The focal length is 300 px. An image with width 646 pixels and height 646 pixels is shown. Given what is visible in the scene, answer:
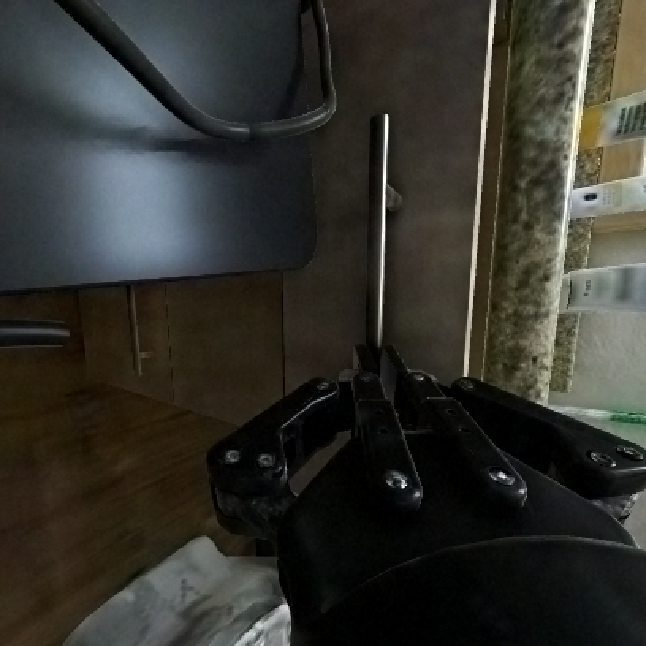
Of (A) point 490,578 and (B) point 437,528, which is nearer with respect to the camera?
(A) point 490,578

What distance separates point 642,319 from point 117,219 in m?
0.806

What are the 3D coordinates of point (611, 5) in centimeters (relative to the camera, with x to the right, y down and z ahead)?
(49.0, -52.5, 59.6)

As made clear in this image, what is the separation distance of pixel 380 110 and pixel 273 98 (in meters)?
0.082

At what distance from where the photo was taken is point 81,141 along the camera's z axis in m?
0.078

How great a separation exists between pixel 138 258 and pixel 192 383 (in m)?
0.388

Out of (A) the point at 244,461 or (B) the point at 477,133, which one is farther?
(B) the point at 477,133

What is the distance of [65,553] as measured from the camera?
24.50 inches

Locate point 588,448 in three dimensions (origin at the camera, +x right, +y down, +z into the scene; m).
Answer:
(0.076, 0.039, 0.086)

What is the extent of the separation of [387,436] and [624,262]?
747 mm

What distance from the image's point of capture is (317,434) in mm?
122

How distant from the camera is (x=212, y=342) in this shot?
0.400 metres

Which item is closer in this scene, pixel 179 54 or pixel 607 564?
pixel 607 564

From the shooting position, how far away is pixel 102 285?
0.081m

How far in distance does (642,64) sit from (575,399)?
59.3 cm

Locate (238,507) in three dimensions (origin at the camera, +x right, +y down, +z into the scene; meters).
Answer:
(-0.024, 0.054, 0.079)

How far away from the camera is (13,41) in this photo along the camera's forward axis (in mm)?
69

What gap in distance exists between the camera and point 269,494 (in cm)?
7.7

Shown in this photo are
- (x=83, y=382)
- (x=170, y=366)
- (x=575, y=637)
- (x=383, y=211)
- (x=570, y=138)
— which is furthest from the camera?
(x=83, y=382)

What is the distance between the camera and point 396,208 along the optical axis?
18.7cm

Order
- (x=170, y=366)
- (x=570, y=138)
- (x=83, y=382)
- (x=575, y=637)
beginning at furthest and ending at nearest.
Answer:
(x=83, y=382) > (x=170, y=366) > (x=570, y=138) > (x=575, y=637)

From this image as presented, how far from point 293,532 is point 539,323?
195 millimetres

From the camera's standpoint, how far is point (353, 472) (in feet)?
0.257
